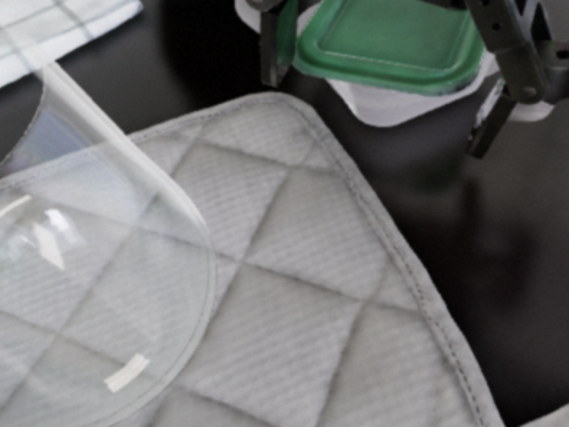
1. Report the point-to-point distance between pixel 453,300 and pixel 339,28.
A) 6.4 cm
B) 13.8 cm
B
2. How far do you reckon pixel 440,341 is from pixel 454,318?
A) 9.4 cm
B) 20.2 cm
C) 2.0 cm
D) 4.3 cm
C
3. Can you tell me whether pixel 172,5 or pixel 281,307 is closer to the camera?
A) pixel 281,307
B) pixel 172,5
A
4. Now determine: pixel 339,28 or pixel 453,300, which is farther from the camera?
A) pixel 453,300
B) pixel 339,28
B
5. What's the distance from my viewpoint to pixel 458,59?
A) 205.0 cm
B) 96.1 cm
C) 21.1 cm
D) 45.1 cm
C
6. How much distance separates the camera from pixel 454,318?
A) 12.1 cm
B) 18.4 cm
B
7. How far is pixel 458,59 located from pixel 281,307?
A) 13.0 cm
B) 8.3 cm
A
